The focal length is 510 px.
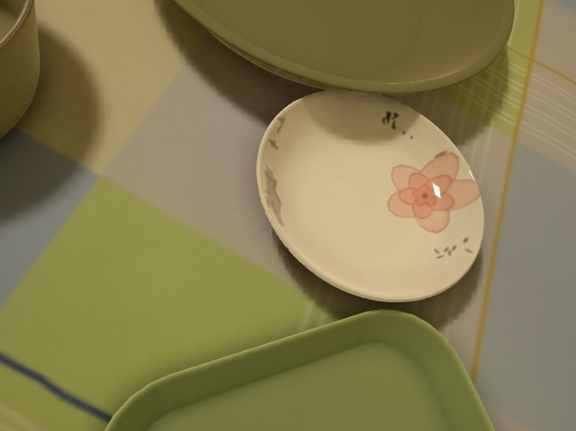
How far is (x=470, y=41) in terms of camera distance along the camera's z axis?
0.915ft

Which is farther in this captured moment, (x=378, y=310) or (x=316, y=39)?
(x=316, y=39)

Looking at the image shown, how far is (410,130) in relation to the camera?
9.43 inches

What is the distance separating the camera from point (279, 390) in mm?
183

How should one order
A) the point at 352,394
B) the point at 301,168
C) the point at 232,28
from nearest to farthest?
the point at 352,394
the point at 301,168
the point at 232,28

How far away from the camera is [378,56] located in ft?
0.92

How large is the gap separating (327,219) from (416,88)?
7.1 cm

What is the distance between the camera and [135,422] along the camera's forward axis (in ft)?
0.52

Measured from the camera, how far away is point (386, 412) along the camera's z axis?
190mm

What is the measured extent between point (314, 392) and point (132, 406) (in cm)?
6.5

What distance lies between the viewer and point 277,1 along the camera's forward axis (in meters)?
0.28

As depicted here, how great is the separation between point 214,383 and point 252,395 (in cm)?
1.6

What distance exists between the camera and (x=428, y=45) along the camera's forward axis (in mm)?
295

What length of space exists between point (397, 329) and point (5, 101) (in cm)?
16.8

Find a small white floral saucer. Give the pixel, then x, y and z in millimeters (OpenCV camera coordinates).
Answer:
(385,191), at (44, -11, 232)

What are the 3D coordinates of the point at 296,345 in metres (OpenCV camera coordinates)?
(0.003, 0.046, 0.181)

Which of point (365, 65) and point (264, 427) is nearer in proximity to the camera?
point (264, 427)

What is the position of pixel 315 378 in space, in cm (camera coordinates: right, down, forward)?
(1.0, 6.0, 18.8)
